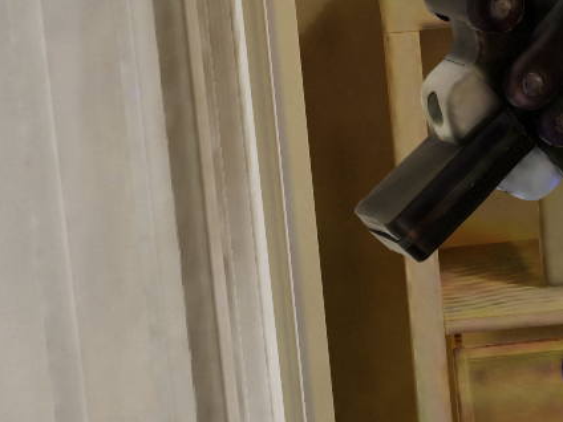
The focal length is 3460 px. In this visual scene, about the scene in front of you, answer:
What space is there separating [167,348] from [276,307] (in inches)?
59.23

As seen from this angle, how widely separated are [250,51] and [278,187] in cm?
8.7

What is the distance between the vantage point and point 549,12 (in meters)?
0.774

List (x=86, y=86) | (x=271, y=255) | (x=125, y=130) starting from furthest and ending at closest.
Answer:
(x=271, y=255) > (x=125, y=130) > (x=86, y=86)

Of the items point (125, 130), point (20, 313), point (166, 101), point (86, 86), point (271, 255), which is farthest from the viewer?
point (271, 255)

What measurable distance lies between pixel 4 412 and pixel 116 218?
202 millimetres

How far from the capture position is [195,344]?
2.445ft

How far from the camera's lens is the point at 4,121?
348 mm

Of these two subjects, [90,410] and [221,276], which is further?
[221,276]

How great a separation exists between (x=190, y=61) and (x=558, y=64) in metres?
0.085

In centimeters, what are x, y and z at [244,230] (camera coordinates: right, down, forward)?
(-0.8, 0.4, 77.9)

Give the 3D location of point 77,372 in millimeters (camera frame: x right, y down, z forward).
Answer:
(-25, 20, 420)

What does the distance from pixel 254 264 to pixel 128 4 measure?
17.3 cm

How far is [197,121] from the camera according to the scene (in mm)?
737

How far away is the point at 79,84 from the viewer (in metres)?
0.467

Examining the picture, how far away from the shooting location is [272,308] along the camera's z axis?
2.121 meters

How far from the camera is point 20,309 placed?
345 millimetres

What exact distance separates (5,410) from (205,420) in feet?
1.408

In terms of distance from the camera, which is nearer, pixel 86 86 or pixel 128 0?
pixel 86 86

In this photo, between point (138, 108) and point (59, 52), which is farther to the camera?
point (138, 108)

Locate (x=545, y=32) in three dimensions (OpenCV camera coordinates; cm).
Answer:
(5.8, -3.9, 75.9)

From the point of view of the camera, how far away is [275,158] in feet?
6.970

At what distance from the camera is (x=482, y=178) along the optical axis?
0.763 m
